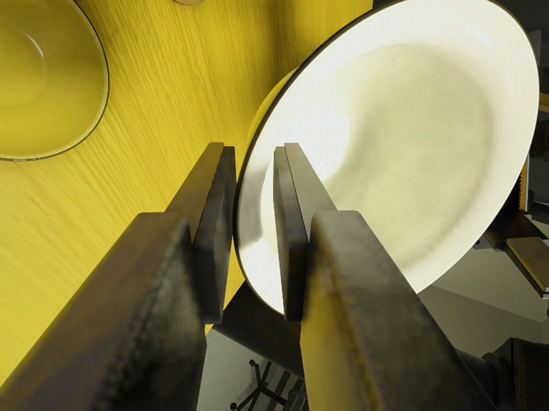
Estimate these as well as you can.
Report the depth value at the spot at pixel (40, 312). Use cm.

around 20.5 cm

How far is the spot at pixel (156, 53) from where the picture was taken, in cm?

around 23.1 cm

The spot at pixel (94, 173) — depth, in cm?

around 21.3 cm

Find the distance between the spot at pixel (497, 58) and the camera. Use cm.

around 7.0 cm

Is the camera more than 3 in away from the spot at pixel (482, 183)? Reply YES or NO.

YES

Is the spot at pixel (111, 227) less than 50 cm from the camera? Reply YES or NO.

YES

